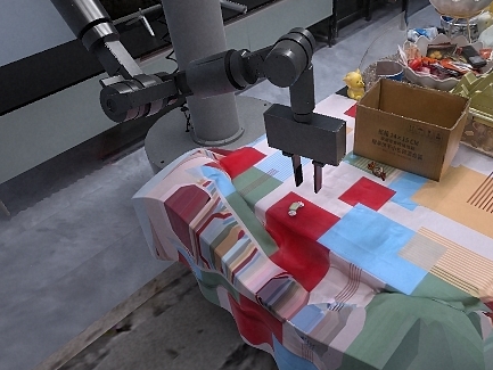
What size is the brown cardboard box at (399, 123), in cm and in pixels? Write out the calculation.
True size ≈ 26.7 cm
Edges: (355, 110), (459, 141)
Apparent size = √((459 - 355)² + (141 - 110)²) = 109 px
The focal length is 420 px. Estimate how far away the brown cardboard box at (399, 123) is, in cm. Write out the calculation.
Distance = focal length · true size / apparent size = 420 · 26.7 / 109 = 102.9 cm
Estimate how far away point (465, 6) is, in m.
1.166
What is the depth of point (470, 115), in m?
1.064
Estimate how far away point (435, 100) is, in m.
1.056
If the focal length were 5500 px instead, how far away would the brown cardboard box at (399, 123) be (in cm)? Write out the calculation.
Distance = focal length · true size / apparent size = 5500 · 26.7 / 109 = 1347.2 cm
